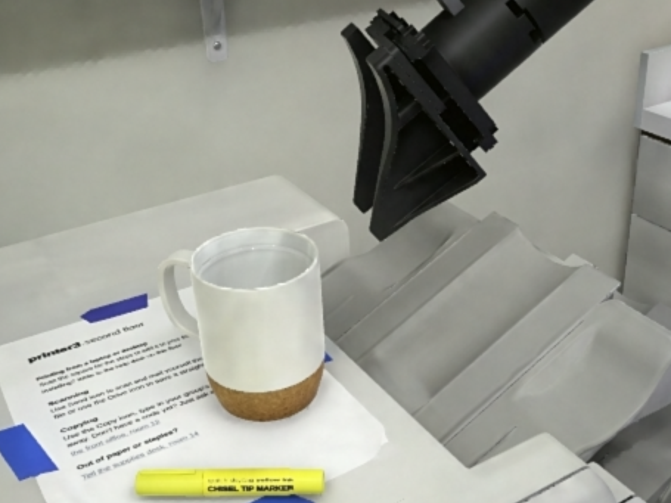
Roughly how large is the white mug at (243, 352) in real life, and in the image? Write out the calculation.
Actual span ≈ 13.4 cm
Edge pixels: (236, 230), (247, 420)
Apparent span = √((247 - 236)² + (420 - 230)²) = 190 px
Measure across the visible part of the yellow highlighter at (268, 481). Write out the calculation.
Actual span ≈ 7.6 cm
Edge pixels: (202, 481), (324, 481)
Apparent span = 324 - 202 = 122 px
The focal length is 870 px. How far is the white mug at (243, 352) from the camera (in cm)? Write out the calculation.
Depth = focal length × actual span / apparent span = 870 × 13.4 / 190 = 61.4 cm
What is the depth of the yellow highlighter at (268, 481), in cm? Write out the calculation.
Depth = focal length × actual span / apparent span = 870 × 7.6 / 122 = 54.2 cm
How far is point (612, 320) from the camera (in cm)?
72.5
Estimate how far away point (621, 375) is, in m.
0.699
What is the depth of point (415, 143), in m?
0.527
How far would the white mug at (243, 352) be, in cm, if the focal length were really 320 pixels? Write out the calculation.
Depth = focal length × actual span / apparent span = 320 × 13.4 / 190 = 22.6 cm
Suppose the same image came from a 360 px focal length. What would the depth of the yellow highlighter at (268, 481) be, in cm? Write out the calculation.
Depth = focal length × actual span / apparent span = 360 × 7.6 / 122 = 22.4 cm
